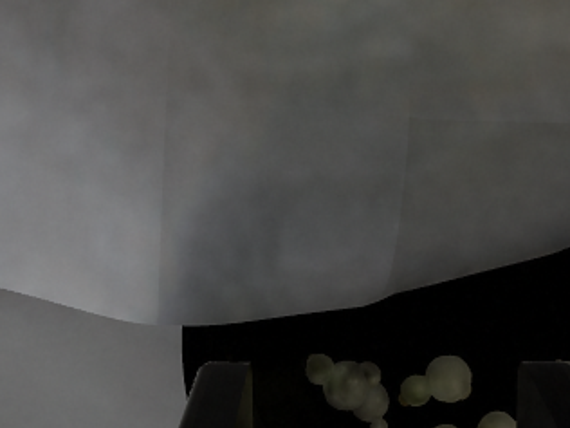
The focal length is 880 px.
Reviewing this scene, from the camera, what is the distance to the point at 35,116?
22.1 cm

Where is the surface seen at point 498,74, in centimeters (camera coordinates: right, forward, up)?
(5.0, 19.8, 3.2)

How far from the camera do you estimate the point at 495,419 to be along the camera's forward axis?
0.279m

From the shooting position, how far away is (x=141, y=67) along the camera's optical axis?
20.6 cm

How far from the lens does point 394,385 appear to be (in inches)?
11.16

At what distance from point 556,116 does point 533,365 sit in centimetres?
9.7

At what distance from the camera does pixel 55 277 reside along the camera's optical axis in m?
0.228

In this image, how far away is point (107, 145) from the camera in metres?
0.212

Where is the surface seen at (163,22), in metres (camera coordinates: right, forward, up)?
(-0.028, 0.203, 0.045)

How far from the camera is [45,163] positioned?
0.729 ft

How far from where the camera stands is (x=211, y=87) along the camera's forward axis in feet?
0.660

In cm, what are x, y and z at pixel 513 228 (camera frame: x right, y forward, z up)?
(5.6, 21.5, -0.3)

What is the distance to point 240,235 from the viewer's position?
20.9 centimetres
